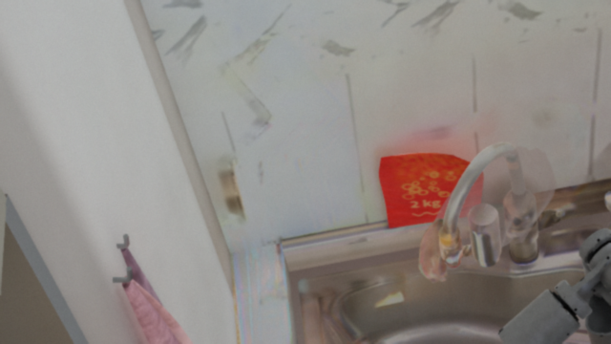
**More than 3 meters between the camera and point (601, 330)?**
No

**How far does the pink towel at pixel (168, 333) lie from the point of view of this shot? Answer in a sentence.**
It's about 1.52 meters away.

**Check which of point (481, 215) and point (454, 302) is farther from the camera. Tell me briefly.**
Looks like point (454, 302).

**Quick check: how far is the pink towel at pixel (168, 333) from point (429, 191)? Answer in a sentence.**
I get 0.89 meters.

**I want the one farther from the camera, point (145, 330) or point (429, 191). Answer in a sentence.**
The farther one is point (429, 191).

